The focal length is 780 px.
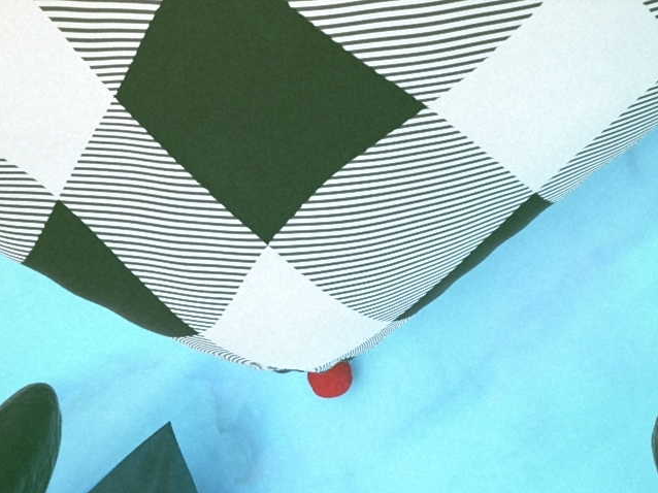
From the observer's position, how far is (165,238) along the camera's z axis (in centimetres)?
33.7

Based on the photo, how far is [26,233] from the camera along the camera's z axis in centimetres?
35.1

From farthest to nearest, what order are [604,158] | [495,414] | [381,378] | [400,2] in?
1. [381,378]
2. [495,414]
3. [604,158]
4. [400,2]

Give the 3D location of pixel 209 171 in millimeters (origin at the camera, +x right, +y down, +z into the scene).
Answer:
(-47, -30, 312)

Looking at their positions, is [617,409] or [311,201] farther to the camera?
[617,409]

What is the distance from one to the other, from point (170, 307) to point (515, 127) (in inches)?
7.07

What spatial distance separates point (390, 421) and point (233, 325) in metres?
0.203

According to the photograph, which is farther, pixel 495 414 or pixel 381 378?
pixel 381 378

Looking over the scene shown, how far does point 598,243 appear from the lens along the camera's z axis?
1.495 ft

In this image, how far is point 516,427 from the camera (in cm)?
48.4

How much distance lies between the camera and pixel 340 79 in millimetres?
288

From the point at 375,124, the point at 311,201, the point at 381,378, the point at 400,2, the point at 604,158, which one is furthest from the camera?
the point at 381,378

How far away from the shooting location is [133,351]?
2.123 feet

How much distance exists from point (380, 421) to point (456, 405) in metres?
0.062

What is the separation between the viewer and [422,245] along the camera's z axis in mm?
347

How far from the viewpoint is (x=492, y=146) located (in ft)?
1.037

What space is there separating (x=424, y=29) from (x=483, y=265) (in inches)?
9.72

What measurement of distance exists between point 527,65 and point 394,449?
32.0 centimetres

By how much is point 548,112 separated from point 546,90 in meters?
0.011

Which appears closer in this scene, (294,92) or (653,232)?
(294,92)

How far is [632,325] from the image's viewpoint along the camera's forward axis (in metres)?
0.443

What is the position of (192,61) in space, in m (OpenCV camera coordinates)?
(-0.050, -0.068, 0.287)

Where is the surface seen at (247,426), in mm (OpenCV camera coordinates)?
(-65, 144, 625)
